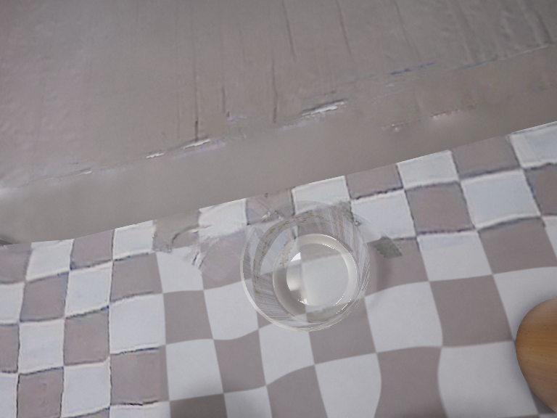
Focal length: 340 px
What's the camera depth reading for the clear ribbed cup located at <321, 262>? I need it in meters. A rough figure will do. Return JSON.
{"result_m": 0.24}
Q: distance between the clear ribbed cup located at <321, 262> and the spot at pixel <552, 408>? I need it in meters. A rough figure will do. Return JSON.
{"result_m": 0.15}
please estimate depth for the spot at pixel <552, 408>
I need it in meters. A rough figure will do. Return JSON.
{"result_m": 0.20}
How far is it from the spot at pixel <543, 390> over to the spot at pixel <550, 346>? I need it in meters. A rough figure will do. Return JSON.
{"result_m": 0.03}
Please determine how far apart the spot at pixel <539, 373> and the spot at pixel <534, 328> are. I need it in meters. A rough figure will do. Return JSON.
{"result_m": 0.02}
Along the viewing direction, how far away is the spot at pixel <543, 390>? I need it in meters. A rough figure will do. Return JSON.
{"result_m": 0.19}
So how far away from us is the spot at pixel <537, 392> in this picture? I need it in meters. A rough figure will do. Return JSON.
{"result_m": 0.20}
